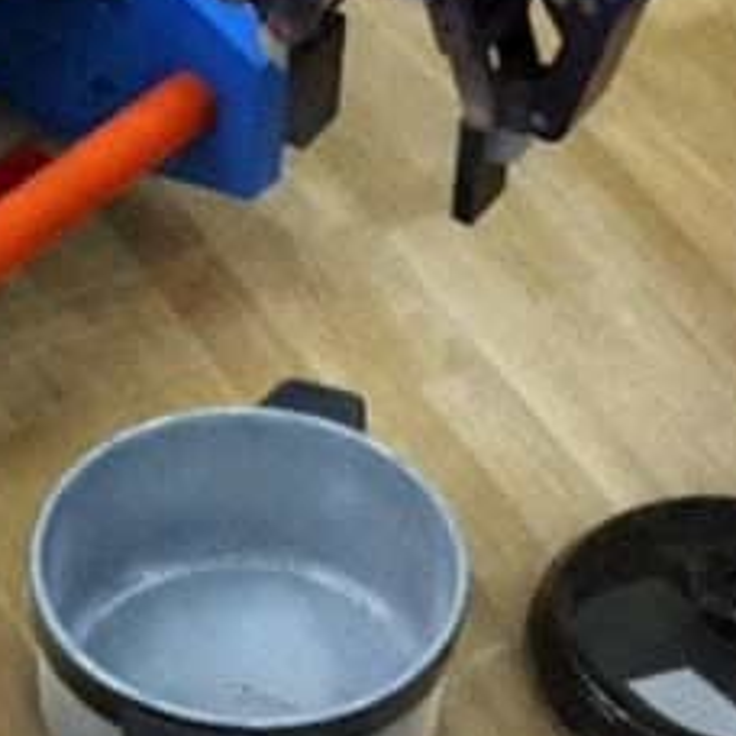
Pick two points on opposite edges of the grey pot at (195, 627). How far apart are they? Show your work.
True span ≈ 12.6 cm
Edges: (29, 603), (464, 603)
Span in the image = 464 − 29 = 435 px
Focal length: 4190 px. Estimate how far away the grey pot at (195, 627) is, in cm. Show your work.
Distance from the camera = focal length × true span ÷ span in the image = 4190 × 12.6 ÷ 435 = 121.4 cm
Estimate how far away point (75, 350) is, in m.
1.333
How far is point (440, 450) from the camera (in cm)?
131.5
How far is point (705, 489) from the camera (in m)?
1.313
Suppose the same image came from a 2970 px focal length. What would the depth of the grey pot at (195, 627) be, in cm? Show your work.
Distance from the camera = focal length × true span ÷ span in the image = 2970 × 12.6 ÷ 435 = 86.0 cm
